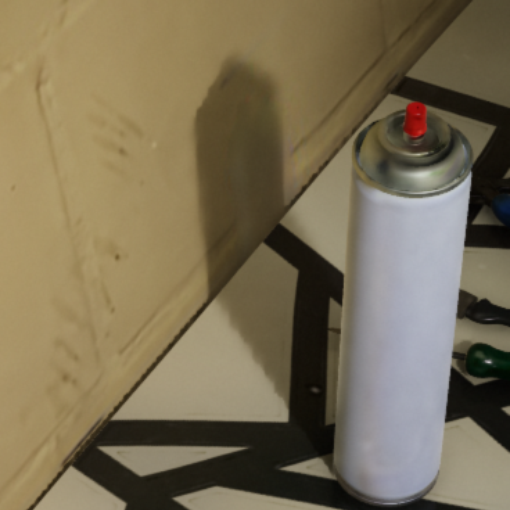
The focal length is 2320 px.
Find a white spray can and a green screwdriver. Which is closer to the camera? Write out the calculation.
White spray can: at (401, 223), depth ≈ 101.2 cm
Green screwdriver: at (491, 361), depth ≈ 119.2 cm
Depths: 101.2 < 119.2
Closer: white spray can
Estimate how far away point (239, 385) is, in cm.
120.9
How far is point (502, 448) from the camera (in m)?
1.171
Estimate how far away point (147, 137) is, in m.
1.174
